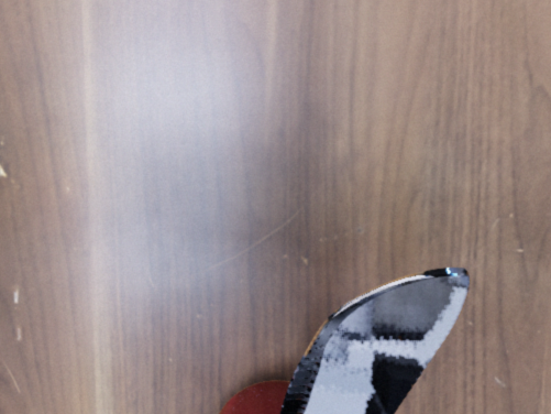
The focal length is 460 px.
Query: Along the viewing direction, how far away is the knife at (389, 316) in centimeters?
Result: 5.2
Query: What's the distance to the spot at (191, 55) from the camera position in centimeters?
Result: 26.7
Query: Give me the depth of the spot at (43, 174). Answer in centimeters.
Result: 26.6
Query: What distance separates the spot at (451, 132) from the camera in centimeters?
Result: 28.2
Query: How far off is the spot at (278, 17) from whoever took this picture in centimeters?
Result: 26.9
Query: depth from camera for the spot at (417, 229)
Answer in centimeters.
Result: 28.5
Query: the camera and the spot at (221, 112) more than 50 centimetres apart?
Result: no
